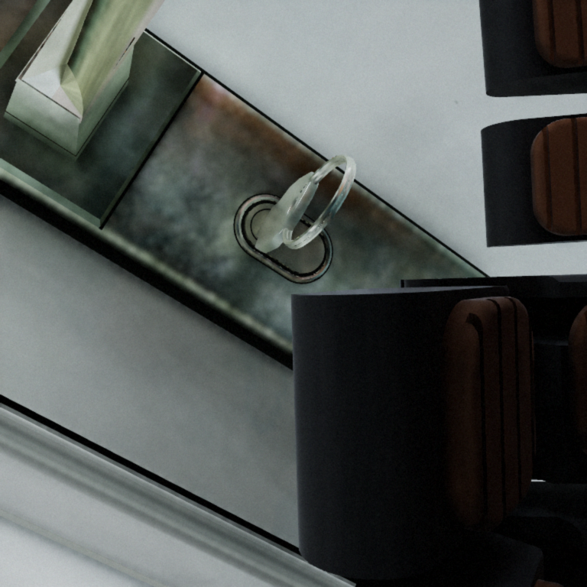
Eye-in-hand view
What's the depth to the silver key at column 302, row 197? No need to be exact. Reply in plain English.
Around 18cm.
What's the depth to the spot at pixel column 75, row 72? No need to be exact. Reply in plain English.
Around 14cm.
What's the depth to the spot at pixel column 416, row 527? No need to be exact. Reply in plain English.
Around 4cm.
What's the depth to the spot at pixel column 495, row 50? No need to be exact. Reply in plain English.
Around 10cm.
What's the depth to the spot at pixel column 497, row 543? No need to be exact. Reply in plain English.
Around 6cm.
